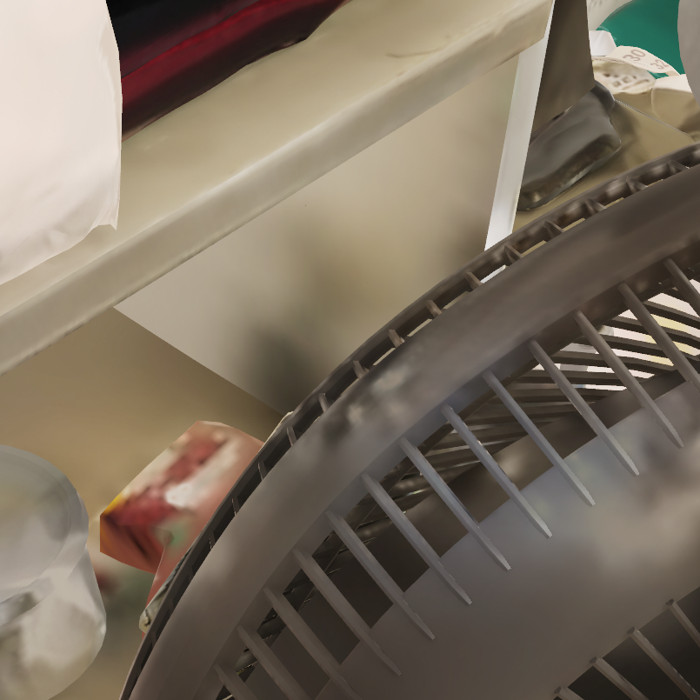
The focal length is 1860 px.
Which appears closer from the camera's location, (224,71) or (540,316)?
(540,316)

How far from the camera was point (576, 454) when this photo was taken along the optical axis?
45.8 centimetres

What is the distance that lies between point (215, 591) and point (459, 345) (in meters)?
0.094

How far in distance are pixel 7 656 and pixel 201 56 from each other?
0.294m

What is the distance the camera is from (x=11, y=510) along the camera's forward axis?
85.2cm

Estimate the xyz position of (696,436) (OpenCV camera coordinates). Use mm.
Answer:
(84, 21, 454)

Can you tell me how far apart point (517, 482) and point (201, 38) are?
279 millimetres

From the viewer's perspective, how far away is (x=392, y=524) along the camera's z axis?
502mm

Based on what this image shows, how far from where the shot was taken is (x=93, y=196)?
1.960 feet

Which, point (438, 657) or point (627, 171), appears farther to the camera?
point (627, 171)

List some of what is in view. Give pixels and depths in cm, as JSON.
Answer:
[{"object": "clothing tag", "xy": [642, 56], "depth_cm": 109.7}]

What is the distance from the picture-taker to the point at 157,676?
51.2 centimetres

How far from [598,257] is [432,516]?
8.2 cm

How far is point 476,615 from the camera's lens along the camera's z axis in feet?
1.499

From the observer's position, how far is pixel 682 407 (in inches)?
18.00

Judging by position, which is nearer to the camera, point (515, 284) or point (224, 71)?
point (515, 284)

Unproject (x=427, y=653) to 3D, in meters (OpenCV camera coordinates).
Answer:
(0.019, 0.075, 0.461)

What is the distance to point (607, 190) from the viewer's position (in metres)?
0.516
